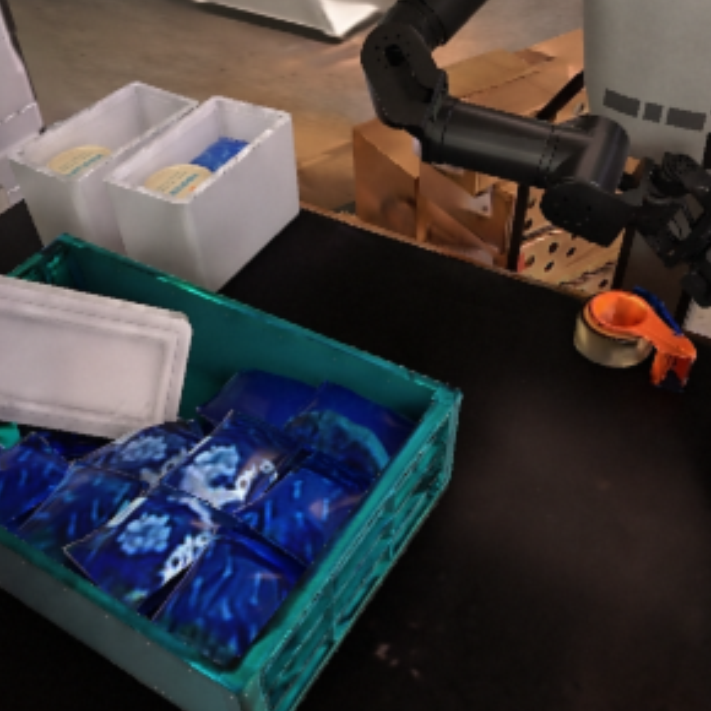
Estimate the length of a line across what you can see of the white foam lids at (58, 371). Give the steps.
True span ≈ 15.9 cm
Opposite edges: (49, 428), (71, 297)
Span in the image = √((71 - 49)² + (428 - 297)²) = 133 px
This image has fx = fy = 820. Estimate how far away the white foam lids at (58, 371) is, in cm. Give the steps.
Depth = focal length · true span / span in the image = 820 · 15.9 / 133 = 98.0 cm
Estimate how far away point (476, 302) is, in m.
1.228
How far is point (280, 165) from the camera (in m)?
1.305
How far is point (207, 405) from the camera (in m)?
1.034
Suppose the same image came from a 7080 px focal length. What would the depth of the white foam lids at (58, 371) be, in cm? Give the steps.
Depth = focal length · true span / span in the image = 7080 · 15.9 / 133 = 846.4 cm
